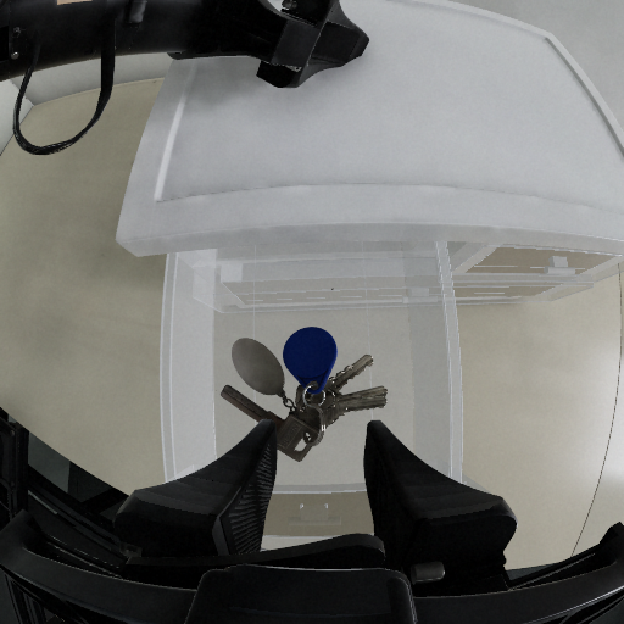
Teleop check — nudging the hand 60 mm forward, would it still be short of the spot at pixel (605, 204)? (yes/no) No.
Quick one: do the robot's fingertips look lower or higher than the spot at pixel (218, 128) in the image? Lower.
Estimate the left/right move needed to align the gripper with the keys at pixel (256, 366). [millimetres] left by 40
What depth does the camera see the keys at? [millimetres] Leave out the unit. 183
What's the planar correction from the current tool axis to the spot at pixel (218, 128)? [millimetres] left by 53, up by 136
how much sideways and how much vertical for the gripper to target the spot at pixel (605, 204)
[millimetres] right by 171, up by 111
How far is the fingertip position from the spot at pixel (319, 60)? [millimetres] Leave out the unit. 183
